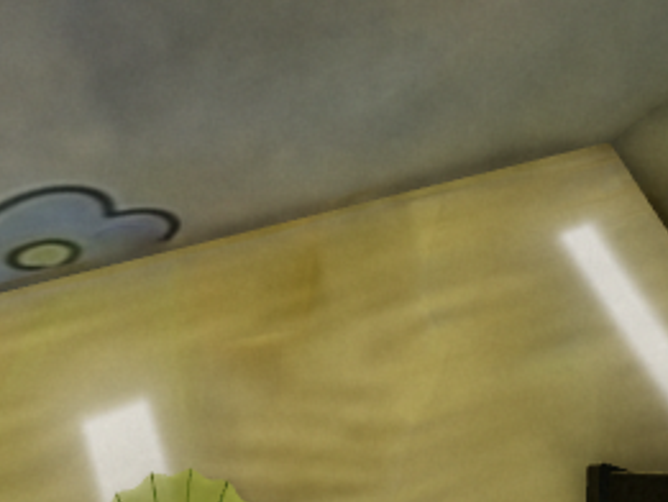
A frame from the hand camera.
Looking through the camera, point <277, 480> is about 23 centimetres away.
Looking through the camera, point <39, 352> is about 22 centimetres away.
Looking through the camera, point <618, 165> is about 30 centimetres away.
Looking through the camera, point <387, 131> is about 23 centimetres away.
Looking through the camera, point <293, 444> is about 23 centimetres away.
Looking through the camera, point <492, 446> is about 25 centimetres away.
